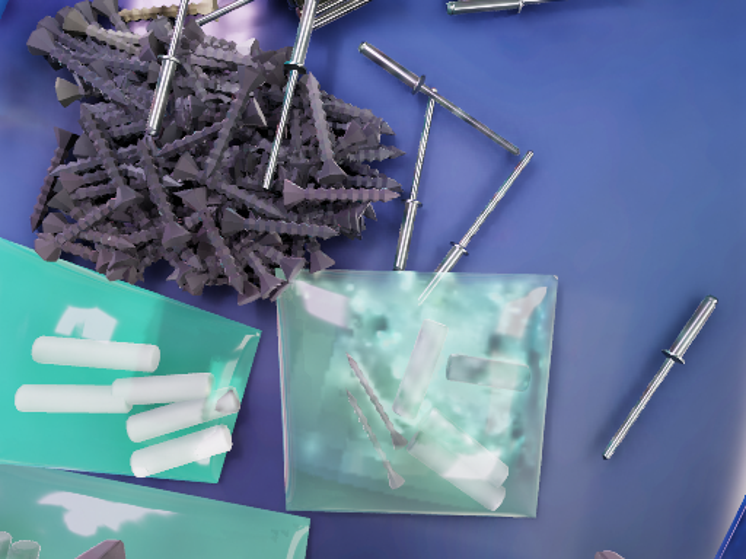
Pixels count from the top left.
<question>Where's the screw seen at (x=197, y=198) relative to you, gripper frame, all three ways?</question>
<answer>1.5 inches left; 2.1 inches up; 2.2 inches forward</answer>
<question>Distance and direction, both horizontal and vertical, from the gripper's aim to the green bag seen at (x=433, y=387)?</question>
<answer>0.6 inches right; 0.6 inches up</answer>
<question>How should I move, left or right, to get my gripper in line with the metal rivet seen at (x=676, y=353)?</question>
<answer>right</answer>
